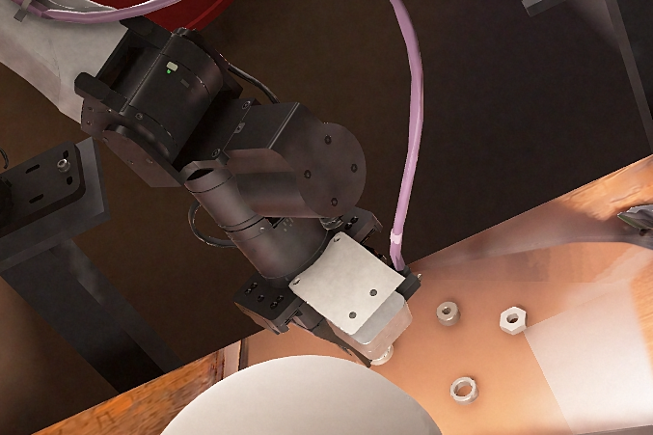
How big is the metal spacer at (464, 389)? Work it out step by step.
Physical size ≈ 1.9 cm
Edges: (453, 398), (476, 382)
Apparent size = √((476 - 453)² + (398 - 382)²) = 28 px
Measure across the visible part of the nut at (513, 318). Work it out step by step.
Physical size ≈ 2.1 cm
Edges: (513, 306), (513, 334)
Apparent size = 334 - 306 = 28 px
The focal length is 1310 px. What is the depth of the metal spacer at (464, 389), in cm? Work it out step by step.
Depth = focal length · physical size / apparent size = 1310 · 1.9 / 28 = 88.9 cm
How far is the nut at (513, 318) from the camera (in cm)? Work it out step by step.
Depth = focal length · physical size / apparent size = 1310 · 2.1 / 28 = 98.2 cm
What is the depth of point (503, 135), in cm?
208.9
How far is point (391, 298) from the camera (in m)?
0.835
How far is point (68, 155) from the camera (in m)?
1.207
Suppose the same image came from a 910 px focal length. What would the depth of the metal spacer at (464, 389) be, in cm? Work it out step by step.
Depth = focal length · physical size / apparent size = 910 · 1.9 / 28 = 61.8 cm
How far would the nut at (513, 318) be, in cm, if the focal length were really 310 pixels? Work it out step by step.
Depth = focal length · physical size / apparent size = 310 · 2.1 / 28 = 23.2 cm
